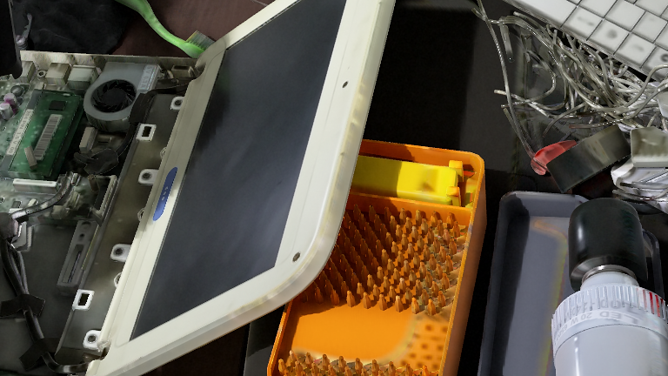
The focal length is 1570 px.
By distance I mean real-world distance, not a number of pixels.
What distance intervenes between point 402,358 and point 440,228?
7.8cm

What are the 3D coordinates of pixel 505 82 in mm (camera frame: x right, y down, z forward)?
(98, -60, 896)

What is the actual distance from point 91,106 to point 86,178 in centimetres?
5.5

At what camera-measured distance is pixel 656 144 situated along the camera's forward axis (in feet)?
2.693

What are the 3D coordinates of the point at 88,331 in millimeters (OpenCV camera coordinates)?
(-142, 83, 912)

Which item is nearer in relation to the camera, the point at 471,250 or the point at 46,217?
the point at 471,250

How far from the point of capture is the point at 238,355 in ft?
3.017

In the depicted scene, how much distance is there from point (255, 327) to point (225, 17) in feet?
1.063

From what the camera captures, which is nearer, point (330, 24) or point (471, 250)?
point (471, 250)

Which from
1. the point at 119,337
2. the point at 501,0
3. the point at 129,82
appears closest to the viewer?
the point at 119,337

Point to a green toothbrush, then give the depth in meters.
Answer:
(196, 40), 1.081 meters

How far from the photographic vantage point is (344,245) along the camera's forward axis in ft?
2.661

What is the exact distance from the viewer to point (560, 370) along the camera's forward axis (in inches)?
29.17

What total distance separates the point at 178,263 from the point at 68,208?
0.149m

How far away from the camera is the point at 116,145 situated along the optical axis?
102.7 cm

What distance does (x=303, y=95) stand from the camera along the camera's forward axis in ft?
2.865

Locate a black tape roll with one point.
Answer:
[571, 163]

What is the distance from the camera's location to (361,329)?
0.783m

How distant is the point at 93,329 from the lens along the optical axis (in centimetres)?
91.3
